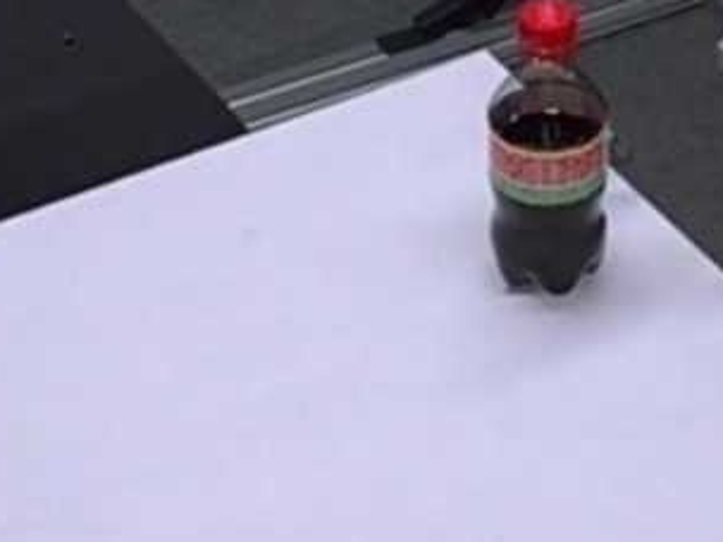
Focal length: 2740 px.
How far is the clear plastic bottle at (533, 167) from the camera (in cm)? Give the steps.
True size ≈ 6.1 cm
Edges: (489, 167), (607, 167)
Size in pixels = 607 - 489 = 118 px
Depth = focal length * true size / size in pixels = 2740 * 6.1 / 118 = 141.6 cm
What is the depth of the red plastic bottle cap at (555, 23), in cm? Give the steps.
True size ≈ 2.9 cm
Edges: (517, 23), (577, 23)
Size in pixels = 577 - 517 = 60 px
Depth = focal length * true size / size in pixels = 2740 * 2.9 / 60 = 132.4 cm
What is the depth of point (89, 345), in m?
1.434
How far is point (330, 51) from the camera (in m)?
2.827
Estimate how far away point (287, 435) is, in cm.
137.3
